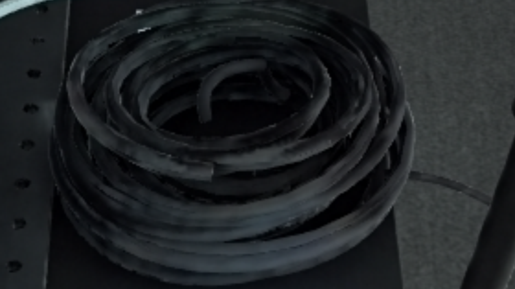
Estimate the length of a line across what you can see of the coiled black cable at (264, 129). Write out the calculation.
Real size ~ 16.1 cm
Edge pixels: (51, 170), (408, 102)
Size in pixels = sqrt((408 - 51)**2 + (170 - 102)**2) = 363 px
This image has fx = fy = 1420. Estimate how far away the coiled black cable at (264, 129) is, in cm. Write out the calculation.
Depth = focal length * real size / size in pixels = 1420 * 16.1 / 363 = 63.0 cm
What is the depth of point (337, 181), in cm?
60.5
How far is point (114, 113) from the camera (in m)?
0.607
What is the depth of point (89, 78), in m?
0.644
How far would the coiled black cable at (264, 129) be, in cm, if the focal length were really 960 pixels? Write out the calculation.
Depth = focal length * real size / size in pixels = 960 * 16.1 / 363 = 42.6 cm
